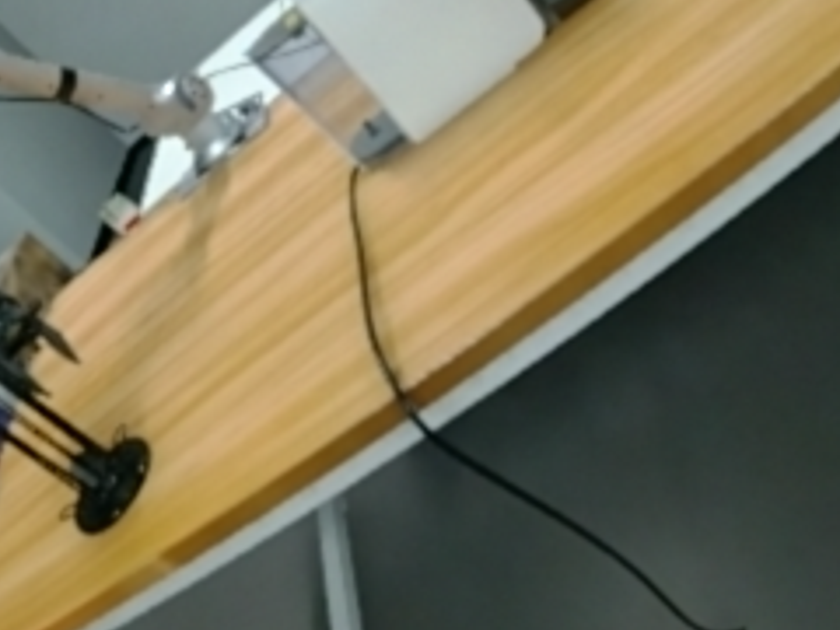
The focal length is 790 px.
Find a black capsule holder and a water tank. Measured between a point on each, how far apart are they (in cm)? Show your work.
Black capsule holder: pixel (120, 488), depth: about 69.1 cm
Water tank: pixel (295, 68), depth: about 71.5 cm
Gap across the image: about 42.1 cm
Depth gap = 71.5 - 69.1 = 2.4 cm
Distance = sqrt(gap across the image^2 + depth gap^2) = sqrt(42.1^2 + 2.4^2) = 42.2 cm
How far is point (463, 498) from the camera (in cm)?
144.1
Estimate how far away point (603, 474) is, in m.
1.260
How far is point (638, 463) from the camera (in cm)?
122.3
